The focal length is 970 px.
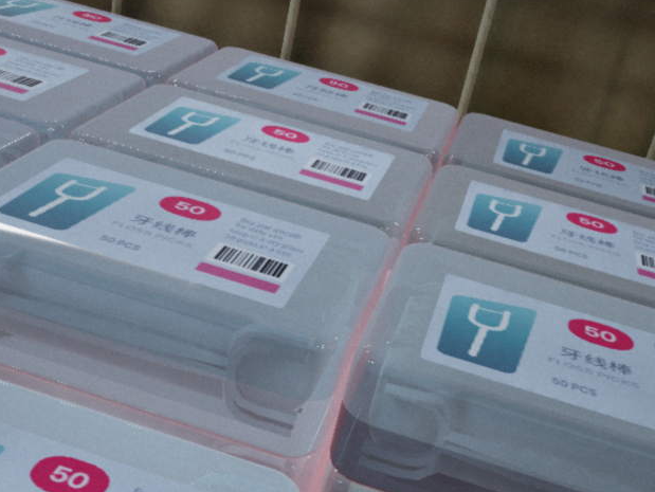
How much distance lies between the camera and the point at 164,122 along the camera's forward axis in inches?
9.49

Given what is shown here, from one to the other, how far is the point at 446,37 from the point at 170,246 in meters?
0.171

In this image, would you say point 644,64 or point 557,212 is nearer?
point 557,212

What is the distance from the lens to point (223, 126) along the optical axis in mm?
247

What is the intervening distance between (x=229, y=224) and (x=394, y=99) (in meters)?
0.122

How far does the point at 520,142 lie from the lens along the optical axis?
0.946 feet

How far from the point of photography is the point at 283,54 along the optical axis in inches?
12.79

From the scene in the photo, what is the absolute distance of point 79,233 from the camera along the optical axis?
0.586ft

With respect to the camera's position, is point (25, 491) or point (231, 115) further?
point (231, 115)

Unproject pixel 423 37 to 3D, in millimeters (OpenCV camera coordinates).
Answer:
(32, -70, 324)

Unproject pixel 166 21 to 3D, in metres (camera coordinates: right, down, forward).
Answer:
(-0.057, -0.079, 0.344)

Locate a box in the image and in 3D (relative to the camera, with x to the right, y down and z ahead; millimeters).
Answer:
(49, 257), at (-49, 2, 169)

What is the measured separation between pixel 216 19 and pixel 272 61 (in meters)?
0.039

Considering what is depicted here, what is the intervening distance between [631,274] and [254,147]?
3.69 inches

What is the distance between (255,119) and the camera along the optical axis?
258 mm

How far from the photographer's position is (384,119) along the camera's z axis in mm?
282

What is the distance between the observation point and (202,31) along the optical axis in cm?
34.2

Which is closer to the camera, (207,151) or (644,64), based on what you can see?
(207,151)
